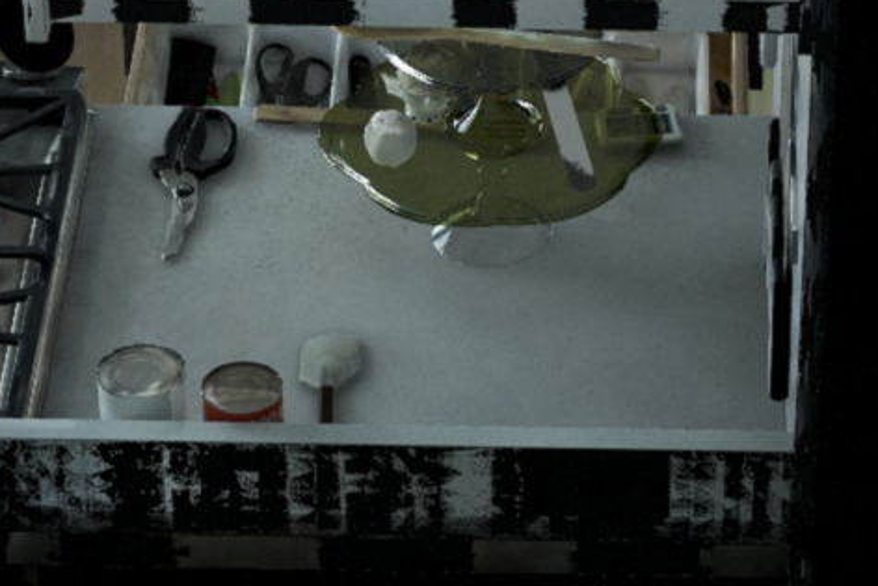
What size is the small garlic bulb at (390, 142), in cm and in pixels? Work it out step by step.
True size ≈ 5.0 cm
Endpoints: (390, 109), (390, 165)
Size in the image = 165 - 109 = 56 px
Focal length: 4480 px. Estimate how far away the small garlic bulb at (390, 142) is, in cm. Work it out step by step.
Distance = focal length · true size / size in the image = 4480 · 5.0 / 56 = 400.0 cm
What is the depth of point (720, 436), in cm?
378.0
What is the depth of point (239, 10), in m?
3.539
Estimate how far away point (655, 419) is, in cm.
396.1
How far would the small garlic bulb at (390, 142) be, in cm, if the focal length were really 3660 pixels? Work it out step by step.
Distance = focal length · true size / size in the image = 3660 · 5.0 / 56 = 326.8 cm
